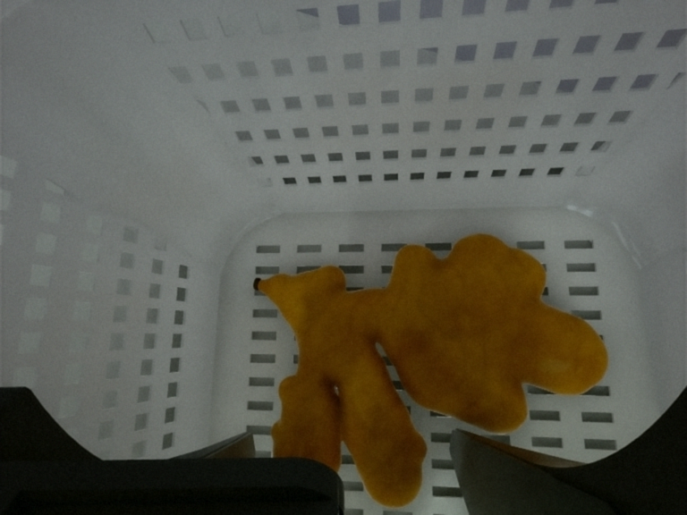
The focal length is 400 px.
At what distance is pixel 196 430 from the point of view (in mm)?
172

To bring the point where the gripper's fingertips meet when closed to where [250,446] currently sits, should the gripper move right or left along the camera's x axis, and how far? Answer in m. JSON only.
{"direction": "left", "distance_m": 0.038}

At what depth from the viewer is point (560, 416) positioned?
161mm

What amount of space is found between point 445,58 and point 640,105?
6.9 centimetres

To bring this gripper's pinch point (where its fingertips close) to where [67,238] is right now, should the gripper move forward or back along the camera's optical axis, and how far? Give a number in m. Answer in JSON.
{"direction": "back", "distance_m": 0.025}

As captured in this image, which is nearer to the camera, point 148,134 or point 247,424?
point 148,134

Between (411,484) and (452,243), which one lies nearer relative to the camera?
(411,484)

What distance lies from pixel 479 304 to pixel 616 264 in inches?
2.84

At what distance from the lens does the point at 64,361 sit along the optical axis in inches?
4.85

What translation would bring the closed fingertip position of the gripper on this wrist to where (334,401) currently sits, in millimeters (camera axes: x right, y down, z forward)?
(-7, -14, 3)

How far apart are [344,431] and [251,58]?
0.436 feet

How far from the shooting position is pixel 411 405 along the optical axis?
16.8cm

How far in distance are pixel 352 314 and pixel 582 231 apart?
0.109 metres

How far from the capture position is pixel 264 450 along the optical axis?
0.563 feet

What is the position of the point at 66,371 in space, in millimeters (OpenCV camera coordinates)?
(-135, 56, 193)

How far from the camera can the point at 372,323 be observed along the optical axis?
15.5cm

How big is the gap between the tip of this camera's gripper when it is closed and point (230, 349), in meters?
0.069

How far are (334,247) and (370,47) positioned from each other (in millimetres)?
91

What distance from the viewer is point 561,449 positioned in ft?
0.518

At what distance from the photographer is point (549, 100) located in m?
0.130

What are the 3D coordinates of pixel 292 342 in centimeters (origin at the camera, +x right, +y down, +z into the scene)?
(-2.3, 3.9, 17.9)

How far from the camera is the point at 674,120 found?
0.133 m

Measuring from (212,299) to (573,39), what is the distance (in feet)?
0.550

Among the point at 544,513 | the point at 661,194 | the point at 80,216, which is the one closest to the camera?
the point at 544,513

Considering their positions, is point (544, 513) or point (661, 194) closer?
point (544, 513)

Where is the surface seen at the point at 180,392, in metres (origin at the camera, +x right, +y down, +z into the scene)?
(-0.069, 0.057, 0.166)

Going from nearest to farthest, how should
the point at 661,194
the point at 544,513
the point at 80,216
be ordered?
the point at 544,513 < the point at 80,216 < the point at 661,194
